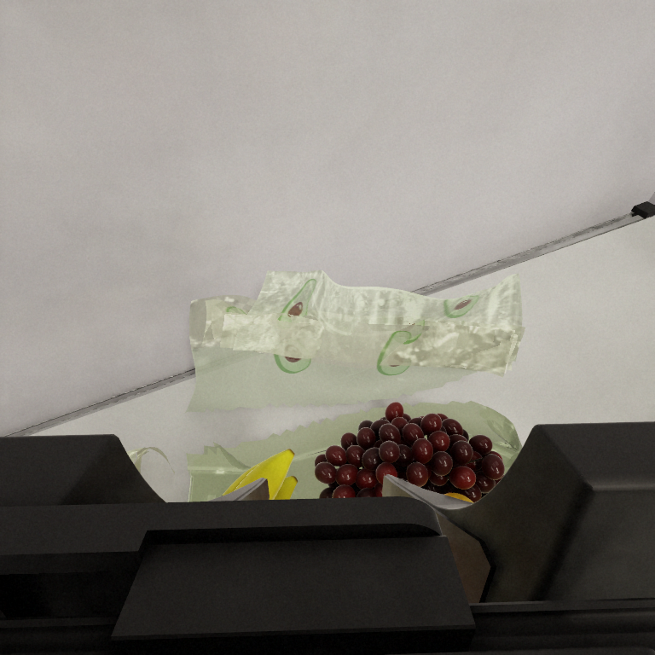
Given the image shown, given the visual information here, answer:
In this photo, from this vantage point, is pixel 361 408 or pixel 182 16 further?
pixel 361 408

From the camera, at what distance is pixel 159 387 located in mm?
458

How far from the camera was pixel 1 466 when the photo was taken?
44 millimetres

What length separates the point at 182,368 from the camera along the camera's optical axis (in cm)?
46.6

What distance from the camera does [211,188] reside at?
32.4 cm

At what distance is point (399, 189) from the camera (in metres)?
0.413

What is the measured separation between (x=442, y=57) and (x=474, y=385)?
1.088 feet

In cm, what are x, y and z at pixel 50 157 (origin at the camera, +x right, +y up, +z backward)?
(-19.6, 12.0, -26.1)

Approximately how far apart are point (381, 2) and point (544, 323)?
0.403 metres

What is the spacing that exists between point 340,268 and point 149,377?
271 mm

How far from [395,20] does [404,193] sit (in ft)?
0.525

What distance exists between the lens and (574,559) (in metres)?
0.047

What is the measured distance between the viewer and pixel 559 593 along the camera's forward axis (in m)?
0.050

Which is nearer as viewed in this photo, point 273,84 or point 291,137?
point 273,84

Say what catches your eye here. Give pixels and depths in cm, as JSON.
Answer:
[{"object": "pale green plastic bag", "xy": [420, 351], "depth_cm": 38.8}]

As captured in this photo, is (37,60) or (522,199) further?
(522,199)

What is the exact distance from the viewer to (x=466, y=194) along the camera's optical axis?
0.464 m

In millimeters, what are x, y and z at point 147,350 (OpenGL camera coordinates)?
(-206, -27, -422)
